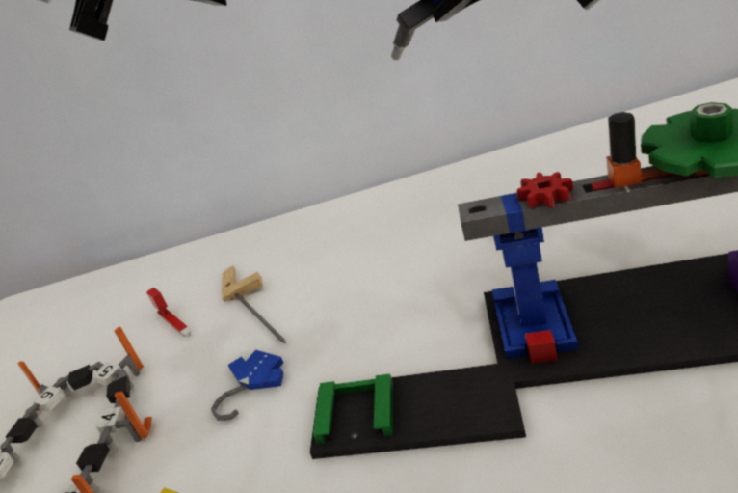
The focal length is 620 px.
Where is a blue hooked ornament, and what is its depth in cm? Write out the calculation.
Location: (256, 377)
Endpoints: (213, 402), (280, 357)
Span in pixels = √((280 - 213)² + (402 - 357)²) = 81 px
True span ≈ 7.4 cm
Depth = focal length · true span / span in pixels = 620 · 7.4 / 81 = 56.6 cm
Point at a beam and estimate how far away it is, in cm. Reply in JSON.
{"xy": [602, 193], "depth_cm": 45.2}
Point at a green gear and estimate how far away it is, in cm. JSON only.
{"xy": [719, 137], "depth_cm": 42.1}
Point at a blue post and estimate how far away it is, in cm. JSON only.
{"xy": [527, 302], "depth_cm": 50.9}
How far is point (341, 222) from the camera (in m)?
0.79
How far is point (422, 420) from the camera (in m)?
0.48
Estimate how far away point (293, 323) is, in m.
0.65
